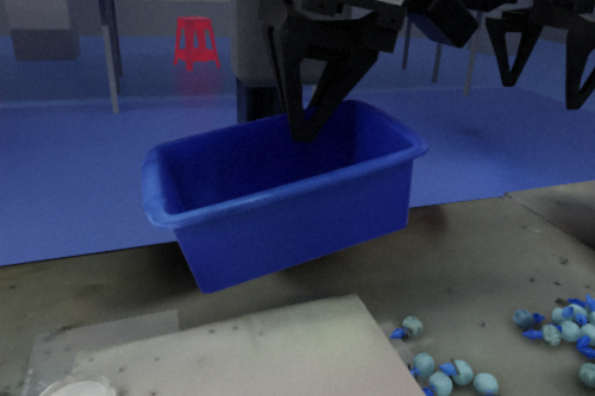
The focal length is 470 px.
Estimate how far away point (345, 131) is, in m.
0.340
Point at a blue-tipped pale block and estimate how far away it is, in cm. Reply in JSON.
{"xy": [489, 387], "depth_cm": 26.2}
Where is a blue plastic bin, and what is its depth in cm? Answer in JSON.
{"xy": [255, 208], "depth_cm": 23.8}
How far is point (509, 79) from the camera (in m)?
0.524
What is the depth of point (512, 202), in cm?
49.9
